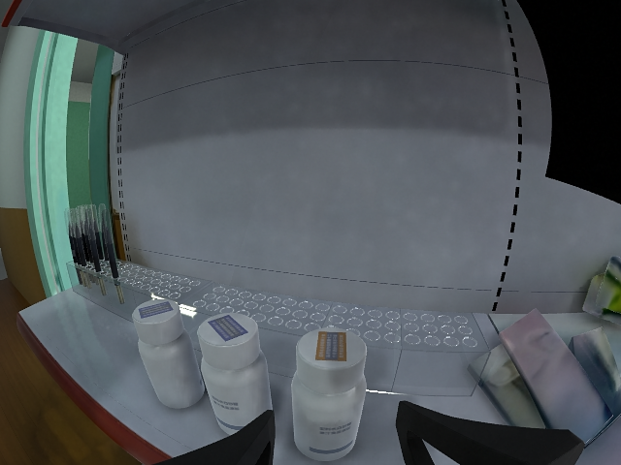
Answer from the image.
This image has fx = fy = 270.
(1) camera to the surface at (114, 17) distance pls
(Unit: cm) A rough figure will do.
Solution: 28 centimetres
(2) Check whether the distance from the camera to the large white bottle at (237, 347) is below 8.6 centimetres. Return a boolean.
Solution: false
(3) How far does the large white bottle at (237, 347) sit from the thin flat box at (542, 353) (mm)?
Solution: 282 millimetres
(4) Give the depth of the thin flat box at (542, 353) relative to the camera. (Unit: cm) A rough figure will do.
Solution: 18 centimetres
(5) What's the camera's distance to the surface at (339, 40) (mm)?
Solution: 294 millimetres
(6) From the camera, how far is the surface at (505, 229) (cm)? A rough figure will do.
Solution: 29 centimetres
